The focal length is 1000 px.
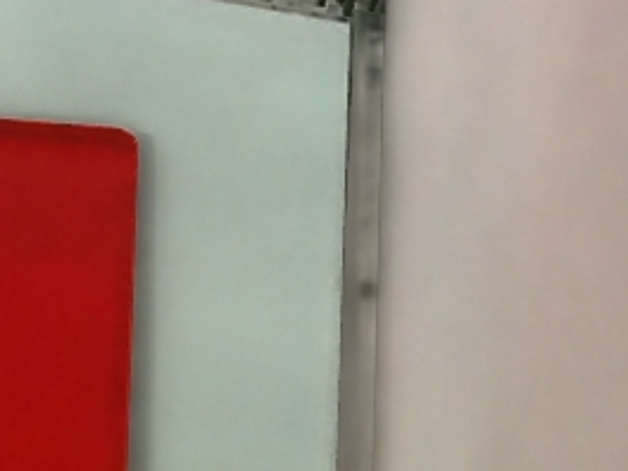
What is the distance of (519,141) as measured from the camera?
395mm

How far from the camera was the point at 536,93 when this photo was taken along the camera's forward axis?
0.39 metres

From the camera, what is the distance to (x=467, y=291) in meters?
0.43

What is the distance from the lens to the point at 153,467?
1.670ft

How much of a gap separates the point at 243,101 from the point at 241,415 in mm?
207

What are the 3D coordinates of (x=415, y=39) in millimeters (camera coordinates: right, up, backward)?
(61, 117, -608)

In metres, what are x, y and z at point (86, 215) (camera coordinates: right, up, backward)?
(-0.129, 0.011, -0.571)

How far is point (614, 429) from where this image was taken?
27.9 centimetres

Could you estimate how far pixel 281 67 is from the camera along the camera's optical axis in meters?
0.65

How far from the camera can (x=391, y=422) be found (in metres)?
0.53

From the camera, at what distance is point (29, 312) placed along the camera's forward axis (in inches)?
21.09

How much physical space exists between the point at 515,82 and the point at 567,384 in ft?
0.48

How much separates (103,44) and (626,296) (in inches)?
17.09

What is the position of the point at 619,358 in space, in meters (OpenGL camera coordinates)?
(0.087, -0.035, -0.283)

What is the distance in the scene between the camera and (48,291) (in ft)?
1.78
